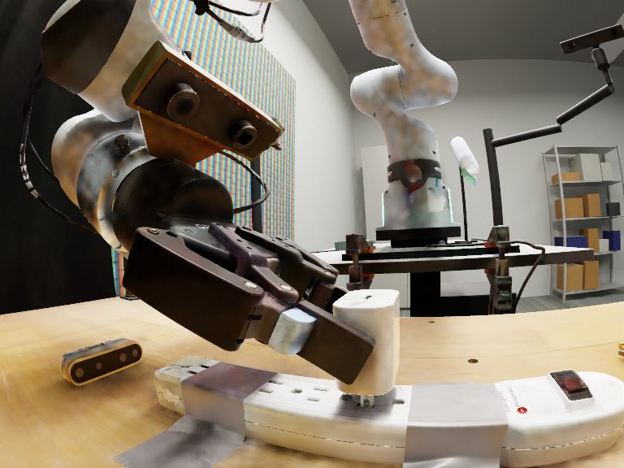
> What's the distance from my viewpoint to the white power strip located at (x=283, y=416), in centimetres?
13.4 cm
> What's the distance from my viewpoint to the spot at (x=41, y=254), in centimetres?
44.0 cm
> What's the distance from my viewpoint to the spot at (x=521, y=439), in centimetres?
8.9 cm
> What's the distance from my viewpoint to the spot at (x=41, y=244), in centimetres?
44.4 cm
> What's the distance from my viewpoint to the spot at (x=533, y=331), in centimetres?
25.8 cm
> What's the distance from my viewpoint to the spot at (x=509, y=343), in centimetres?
24.2 cm
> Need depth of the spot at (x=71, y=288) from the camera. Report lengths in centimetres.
50.4 cm
